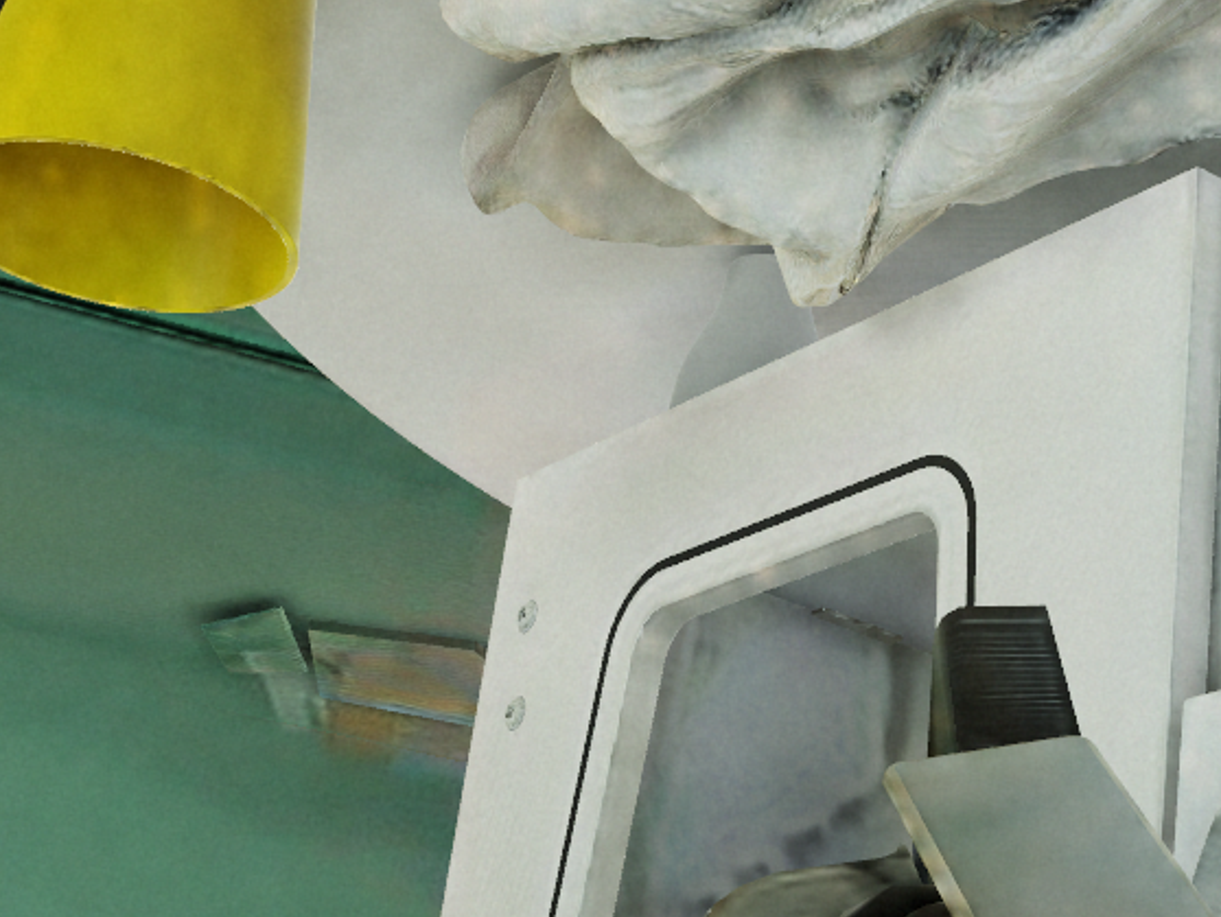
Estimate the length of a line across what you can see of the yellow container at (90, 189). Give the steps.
True size ≈ 6.8 cm
Edges: (4, 5), (306, 150)
Size in pixels = √((306 − 4)² + (150 − 5)²) = 335 px
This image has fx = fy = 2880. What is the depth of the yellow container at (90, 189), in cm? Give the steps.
Distance from the camera = focal length × true size / size in pixels = 2880 × 6.8 / 335 = 58.5 cm
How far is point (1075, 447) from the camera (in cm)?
56.3
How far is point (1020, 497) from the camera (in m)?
0.571
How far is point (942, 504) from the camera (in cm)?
59.1
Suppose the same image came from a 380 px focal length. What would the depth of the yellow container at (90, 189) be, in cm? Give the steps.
Distance from the camera = focal length × true size / size in pixels = 380 × 6.8 / 335 = 7.7 cm
